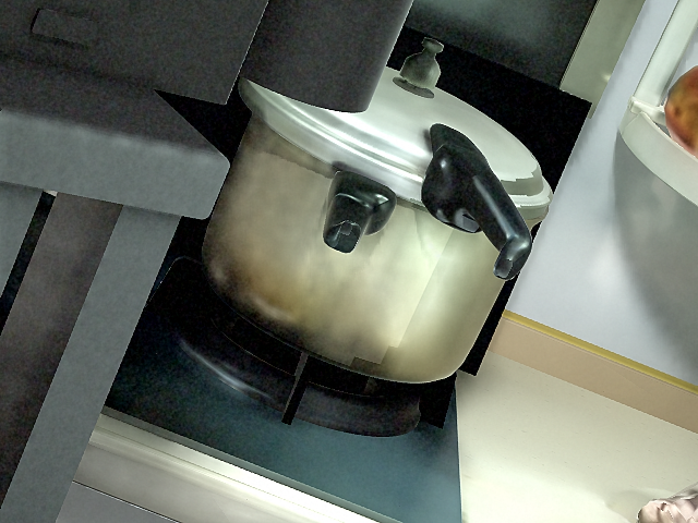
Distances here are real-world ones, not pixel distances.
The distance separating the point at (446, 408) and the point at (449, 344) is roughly 0.13 m.
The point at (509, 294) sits 2.59 m from the camera.
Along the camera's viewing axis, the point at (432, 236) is 2.21 m out.
